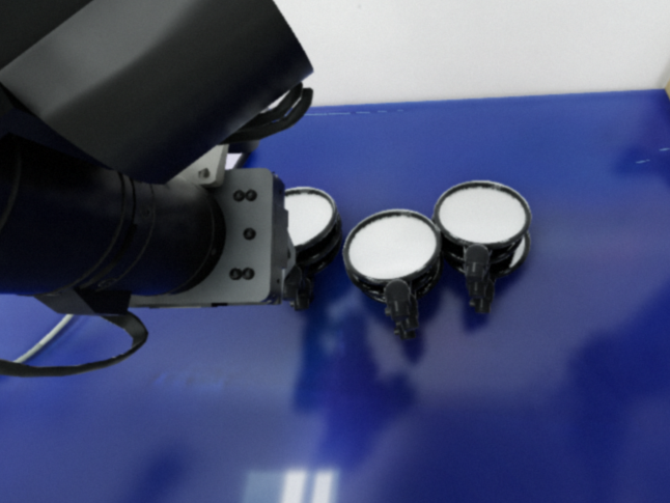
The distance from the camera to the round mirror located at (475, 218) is 11.9in.
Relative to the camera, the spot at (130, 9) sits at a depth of 3.7in.
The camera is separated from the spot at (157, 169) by 4.7in.
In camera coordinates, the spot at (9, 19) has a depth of 3.7in.
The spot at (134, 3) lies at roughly 3.7in from the camera.
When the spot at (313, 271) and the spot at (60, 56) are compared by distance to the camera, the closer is the spot at (60, 56).
